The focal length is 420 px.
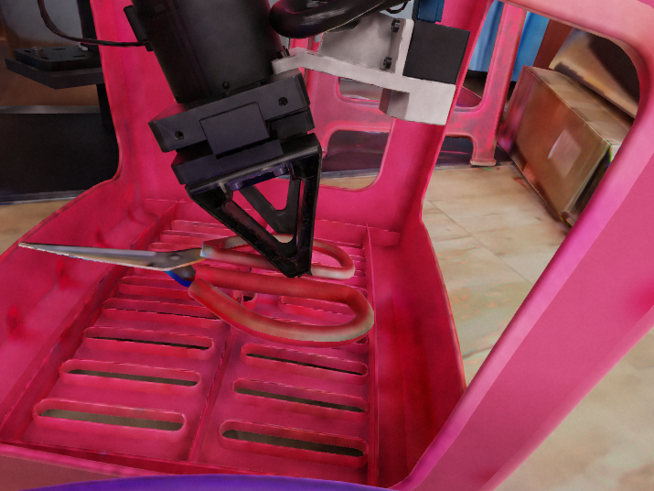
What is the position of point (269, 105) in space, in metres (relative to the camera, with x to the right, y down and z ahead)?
(-0.023, -0.055, 0.163)

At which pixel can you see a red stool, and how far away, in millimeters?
(476, 114), 590 millimeters

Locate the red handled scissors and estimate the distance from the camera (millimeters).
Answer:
(225, 310), 183 millimeters

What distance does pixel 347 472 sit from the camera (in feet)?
0.738

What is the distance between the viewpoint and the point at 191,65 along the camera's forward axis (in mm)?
174

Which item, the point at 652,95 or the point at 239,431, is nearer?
the point at 652,95

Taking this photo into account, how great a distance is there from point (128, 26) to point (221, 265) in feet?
0.702

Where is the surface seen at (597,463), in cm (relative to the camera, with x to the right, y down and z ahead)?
(16.3, 13.1, 25.4)

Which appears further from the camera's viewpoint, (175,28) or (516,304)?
(516,304)

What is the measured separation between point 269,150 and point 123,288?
184 mm

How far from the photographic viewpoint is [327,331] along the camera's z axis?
0.182 meters

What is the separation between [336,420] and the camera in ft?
0.801

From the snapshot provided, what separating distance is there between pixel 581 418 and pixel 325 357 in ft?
0.577

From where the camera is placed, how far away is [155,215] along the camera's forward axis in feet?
1.363

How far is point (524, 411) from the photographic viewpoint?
12.8 centimetres

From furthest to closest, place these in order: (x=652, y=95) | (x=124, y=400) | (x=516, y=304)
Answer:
(x=516, y=304) → (x=124, y=400) → (x=652, y=95)

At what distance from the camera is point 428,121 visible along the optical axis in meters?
0.209

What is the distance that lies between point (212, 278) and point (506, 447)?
0.457ft

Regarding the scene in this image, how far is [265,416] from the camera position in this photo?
0.239 meters
